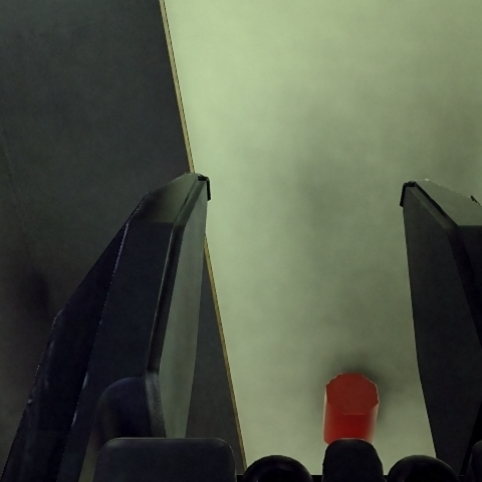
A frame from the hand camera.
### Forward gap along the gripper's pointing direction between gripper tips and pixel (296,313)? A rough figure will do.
~0.05 meters

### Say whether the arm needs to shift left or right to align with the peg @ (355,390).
right

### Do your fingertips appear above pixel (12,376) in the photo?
yes

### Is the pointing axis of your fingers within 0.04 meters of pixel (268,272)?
no

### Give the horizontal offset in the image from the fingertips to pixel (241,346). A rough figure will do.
left: 0.01 meters

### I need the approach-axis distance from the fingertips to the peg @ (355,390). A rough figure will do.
~0.04 meters

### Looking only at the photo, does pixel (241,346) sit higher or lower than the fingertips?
lower

